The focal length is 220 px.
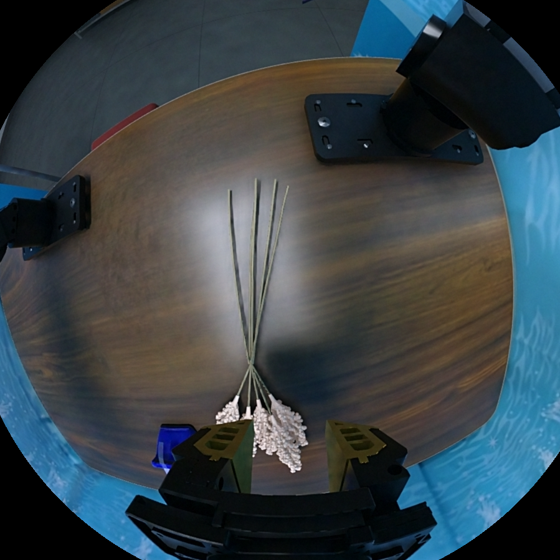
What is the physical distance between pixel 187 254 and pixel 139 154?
0.129m

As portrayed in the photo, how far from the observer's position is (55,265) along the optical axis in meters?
0.204

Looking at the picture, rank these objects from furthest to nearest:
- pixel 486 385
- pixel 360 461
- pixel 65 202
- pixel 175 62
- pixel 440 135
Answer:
pixel 175 62
pixel 486 385
pixel 65 202
pixel 440 135
pixel 360 461

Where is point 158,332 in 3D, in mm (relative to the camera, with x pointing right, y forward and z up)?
(-129, 208, -56)

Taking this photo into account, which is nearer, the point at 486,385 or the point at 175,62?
the point at 486,385

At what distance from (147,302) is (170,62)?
1.541m

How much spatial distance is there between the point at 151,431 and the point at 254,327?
246mm

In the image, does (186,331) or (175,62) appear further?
(175,62)

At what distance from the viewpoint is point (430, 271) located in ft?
0.615

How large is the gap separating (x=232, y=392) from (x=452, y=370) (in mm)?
267

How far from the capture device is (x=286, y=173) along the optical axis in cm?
18.0

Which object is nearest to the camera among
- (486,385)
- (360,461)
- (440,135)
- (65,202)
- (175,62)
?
(360,461)

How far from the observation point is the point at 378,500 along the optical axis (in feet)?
0.164

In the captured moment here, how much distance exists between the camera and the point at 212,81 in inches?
31.37

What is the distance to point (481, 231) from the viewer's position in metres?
0.177

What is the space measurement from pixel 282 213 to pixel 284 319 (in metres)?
0.093

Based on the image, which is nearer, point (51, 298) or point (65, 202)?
point (65, 202)

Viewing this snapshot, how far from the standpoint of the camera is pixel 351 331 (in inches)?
7.86

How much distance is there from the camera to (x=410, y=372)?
205 millimetres

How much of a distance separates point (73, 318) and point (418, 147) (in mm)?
449

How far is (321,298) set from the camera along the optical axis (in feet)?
0.642

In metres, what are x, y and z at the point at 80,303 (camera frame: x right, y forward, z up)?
(-0.262, 0.210, -0.033)

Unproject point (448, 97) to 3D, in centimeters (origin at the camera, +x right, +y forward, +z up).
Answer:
(8.5, 6.2, 9.4)
